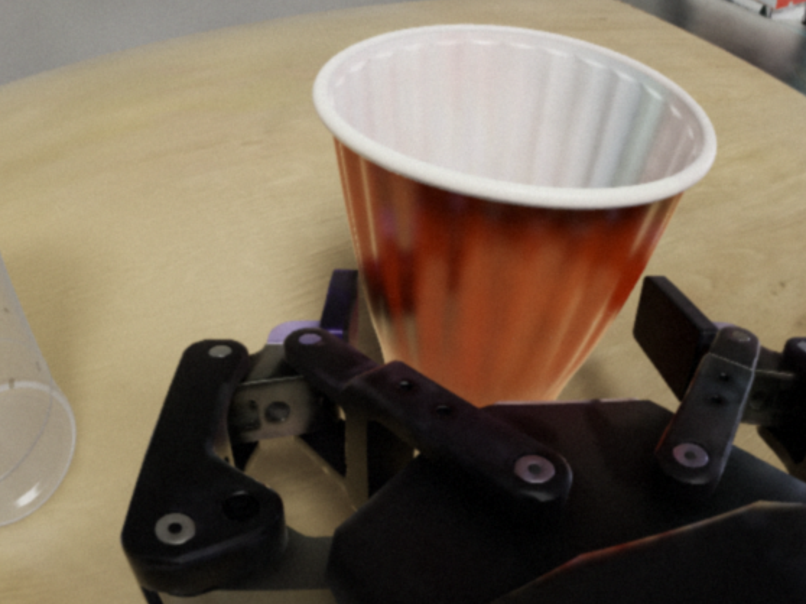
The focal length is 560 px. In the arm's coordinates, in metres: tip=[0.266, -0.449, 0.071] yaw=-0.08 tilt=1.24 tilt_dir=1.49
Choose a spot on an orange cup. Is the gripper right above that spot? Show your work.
Orange cup: pixel (461, 129)
Spot straight below the gripper: (494, 302)
Gap right in the picture: about -0.010 m
Gap up in the picture: about 0.042 m
Picture right, in the arm's axes = (cos(yaw), sin(yaw)) = (cos(-0.08), sin(-0.08)) = (0.997, -0.080)
Picture up, in the arm's axes = (-sin(yaw), cos(yaw)) = (0.080, 0.997)
Move = gap right * picture right + gap up * picture up = -0.010 * (0.997, -0.080) + 0.042 * (0.080, 0.997) = (-0.007, 0.043) m
Target = tip + move = (0.266, -0.449) + (-0.007, 0.043) = (0.259, -0.406) m
Distance to move = sqrt((-0.007)^2 + 0.043^2) = 0.044 m
Lined up (within 0.02 m)? 0.044 >= 0.02, so no
